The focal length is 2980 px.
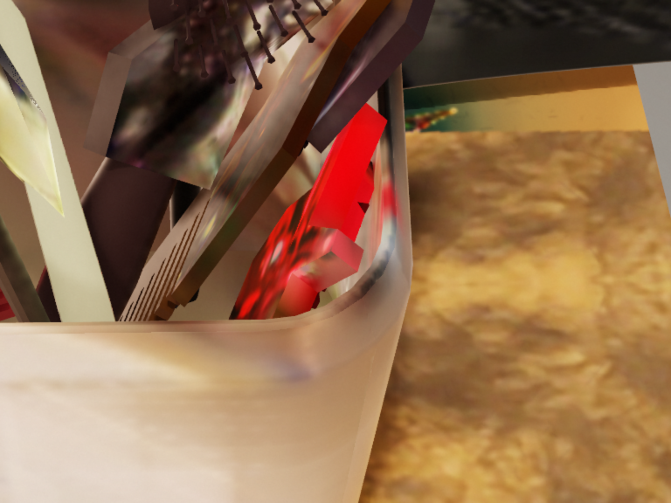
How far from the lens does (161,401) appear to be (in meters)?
0.563

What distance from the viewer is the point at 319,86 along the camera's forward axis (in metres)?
0.568

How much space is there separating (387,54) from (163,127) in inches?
3.08

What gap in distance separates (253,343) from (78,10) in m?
0.102

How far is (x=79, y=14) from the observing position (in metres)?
0.618

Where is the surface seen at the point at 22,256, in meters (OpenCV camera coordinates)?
(-0.072, 0.001, 0.680)

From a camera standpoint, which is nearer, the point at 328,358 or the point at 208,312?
the point at 328,358

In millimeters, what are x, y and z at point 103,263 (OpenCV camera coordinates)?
(-49, 2, 624)

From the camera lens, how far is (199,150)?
2.010 ft

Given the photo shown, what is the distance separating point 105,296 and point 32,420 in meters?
0.058

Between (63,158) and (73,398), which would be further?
(63,158)

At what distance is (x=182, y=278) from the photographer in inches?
23.62

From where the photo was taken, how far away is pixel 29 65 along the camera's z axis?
0.604m

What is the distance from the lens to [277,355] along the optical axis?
55.3 centimetres

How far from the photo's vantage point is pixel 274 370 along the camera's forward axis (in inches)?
21.86

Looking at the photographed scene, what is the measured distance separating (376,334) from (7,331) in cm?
6.9

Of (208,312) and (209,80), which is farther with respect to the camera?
(208,312)
